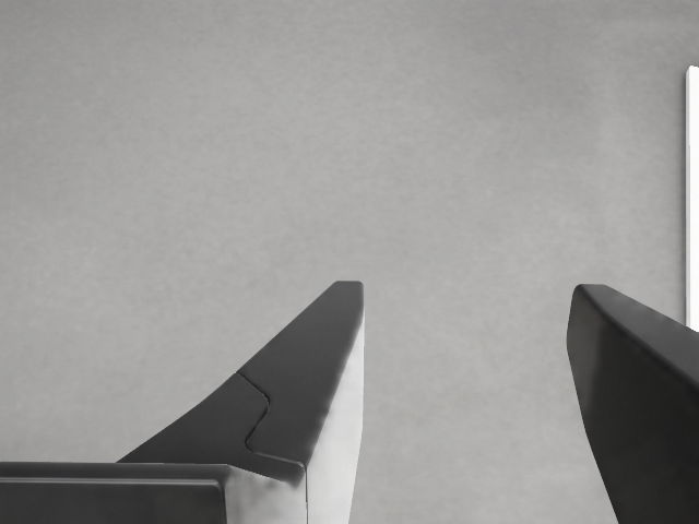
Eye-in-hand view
Question: which of the surface at (318, 207) and the surface at (461, 509) does the camera see from farther away
Answer: surface at (318, 207)

Question: Find the distance between the surface at (182, 307) and the camera. I need it in centimeters. Leave out the unit.
Answer: 41.8

Question: the depth at the surface at (20, 230) (centimeters)? Leave out the unit.
Answer: 43.7

